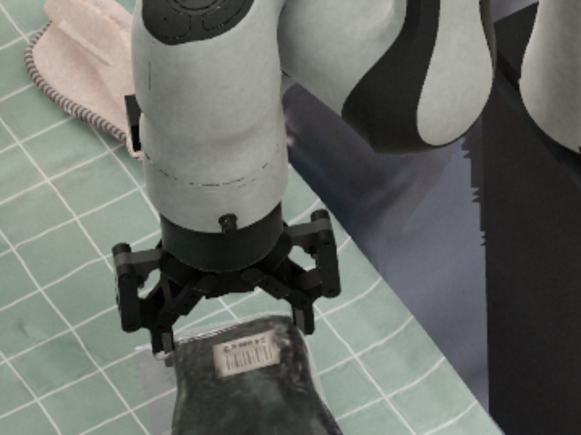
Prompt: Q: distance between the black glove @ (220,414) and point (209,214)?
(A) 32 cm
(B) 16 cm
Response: B

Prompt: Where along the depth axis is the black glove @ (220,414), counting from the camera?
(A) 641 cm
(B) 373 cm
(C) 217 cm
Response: B

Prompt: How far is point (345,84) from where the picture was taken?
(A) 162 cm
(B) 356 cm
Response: B

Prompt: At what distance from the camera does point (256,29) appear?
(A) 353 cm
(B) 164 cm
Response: A

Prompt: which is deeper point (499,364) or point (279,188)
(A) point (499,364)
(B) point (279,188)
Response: A

